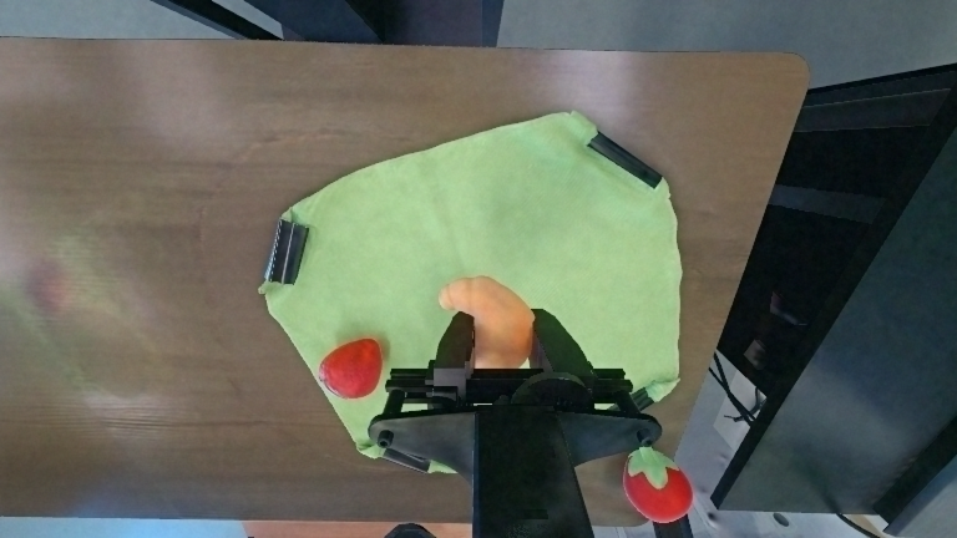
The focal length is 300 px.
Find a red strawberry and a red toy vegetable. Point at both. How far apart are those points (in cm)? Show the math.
Red strawberry: at (343, 364), depth ≈ 21.5 cm
Red toy vegetable: at (669, 486), depth ≈ 24.9 cm
Difference in the image plane ≈ 27.7 cm
Depth difference = 24.9 − 21.5 = 3.4 cm
Straight-line distance = √(difference in the image plane² + depth difference²) = √(27.7² + 3.4²) = 27.9 cm
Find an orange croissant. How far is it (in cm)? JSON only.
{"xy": [495, 302], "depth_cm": 14.0}
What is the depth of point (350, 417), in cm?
27.3
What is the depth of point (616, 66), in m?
0.173
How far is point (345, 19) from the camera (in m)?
0.525
